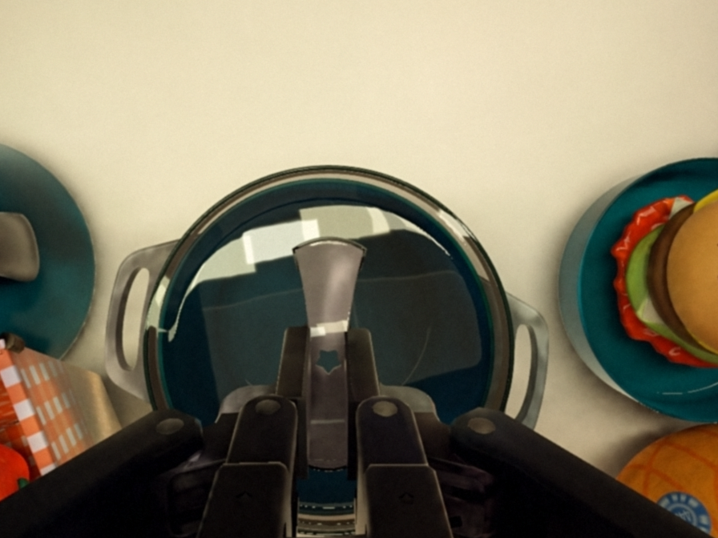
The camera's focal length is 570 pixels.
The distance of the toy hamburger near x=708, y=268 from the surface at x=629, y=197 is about 69 mm.
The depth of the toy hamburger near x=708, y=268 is 214 mm.
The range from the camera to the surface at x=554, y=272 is 275 mm.
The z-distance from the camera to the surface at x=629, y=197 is 274 mm.
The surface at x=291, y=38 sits 268 mm from the camera.
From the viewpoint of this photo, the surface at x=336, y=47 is 269 mm away.
